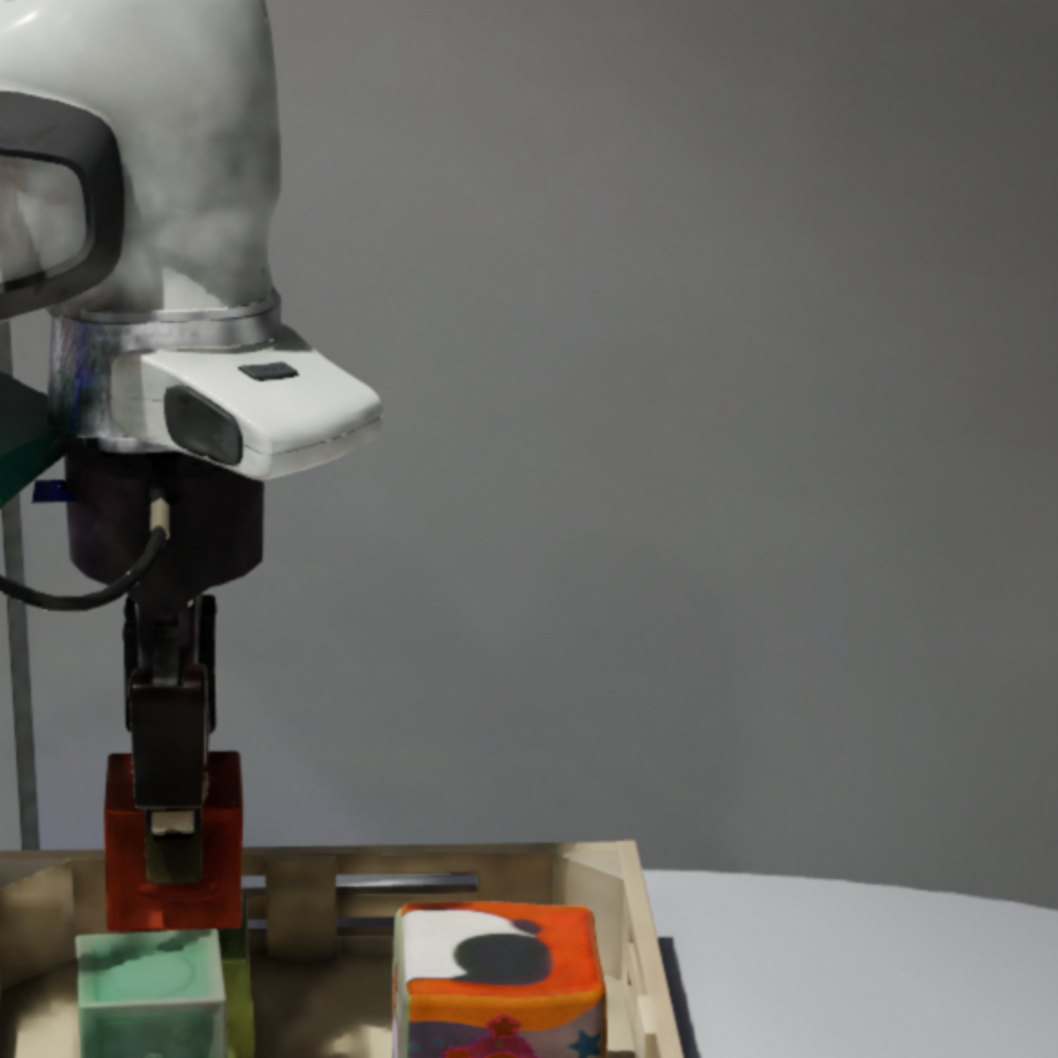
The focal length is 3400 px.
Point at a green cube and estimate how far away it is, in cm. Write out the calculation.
Location: (174, 1055)
Edge pixels: (78, 1032), (225, 1026)
Size in the image = √((225 - 78)² + (1032 - 1026)²) = 147 px
Actual size ≈ 5.3 cm
Depth = focal length × actual size / size in the image = 3400 × 5.3 / 147 = 122.6 cm
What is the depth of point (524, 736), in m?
2.08
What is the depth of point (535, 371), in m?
1.97
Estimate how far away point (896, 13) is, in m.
1.85
